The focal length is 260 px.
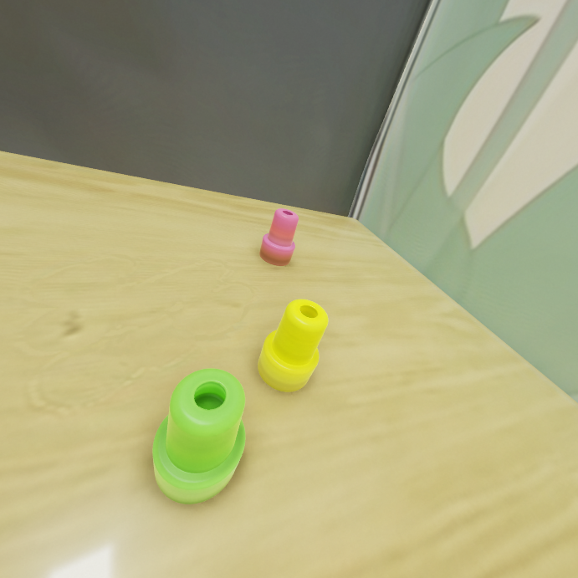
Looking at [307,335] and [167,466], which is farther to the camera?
[307,335]

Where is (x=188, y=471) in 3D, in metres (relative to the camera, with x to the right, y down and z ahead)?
(-0.027, 0.049, 0.068)

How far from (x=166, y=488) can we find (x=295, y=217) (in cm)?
16.5

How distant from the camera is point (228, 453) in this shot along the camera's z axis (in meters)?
0.073

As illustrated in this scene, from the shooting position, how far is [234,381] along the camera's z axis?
69 mm

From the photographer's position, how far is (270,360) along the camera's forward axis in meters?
0.108

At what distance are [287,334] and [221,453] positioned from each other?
46 mm

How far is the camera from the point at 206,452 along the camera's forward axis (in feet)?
0.206

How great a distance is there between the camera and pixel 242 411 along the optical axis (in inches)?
2.54

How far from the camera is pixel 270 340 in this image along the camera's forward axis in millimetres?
115

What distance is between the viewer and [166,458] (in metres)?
0.070

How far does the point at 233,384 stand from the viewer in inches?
2.68

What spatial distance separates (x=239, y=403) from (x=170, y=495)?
0.123 feet

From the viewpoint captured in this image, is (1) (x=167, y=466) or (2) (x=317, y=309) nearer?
(1) (x=167, y=466)

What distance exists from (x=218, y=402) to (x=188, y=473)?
0.063ft

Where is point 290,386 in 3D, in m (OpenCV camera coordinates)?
(0.001, 0.042, 0.111)

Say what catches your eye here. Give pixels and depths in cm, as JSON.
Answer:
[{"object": "yellow stepped cylinder", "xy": [297, 326], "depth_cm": 9.7}, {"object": "pink stepped cylinder", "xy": [280, 234], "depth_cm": 19.1}, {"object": "green stepped cylinder", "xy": [187, 470], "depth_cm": 6.8}]
